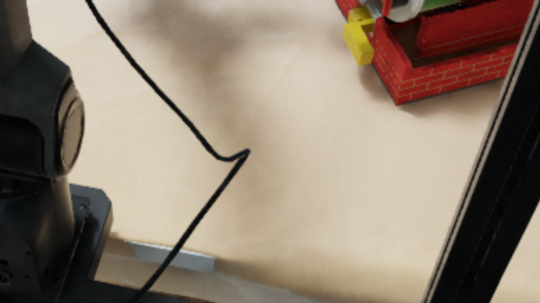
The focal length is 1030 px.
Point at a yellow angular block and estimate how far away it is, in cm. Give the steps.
Pixel: (356, 47)
Opposite edges: (358, 21), (358, 65)
Apparent size = 65 - 21 = 44 px
Real size ≈ 4.1 cm
Depth = focal length * real size / apparent size = 1030 * 4.1 / 44 = 96.0 cm
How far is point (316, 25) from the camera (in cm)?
98.8
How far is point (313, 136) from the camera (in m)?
0.913
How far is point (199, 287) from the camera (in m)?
0.901
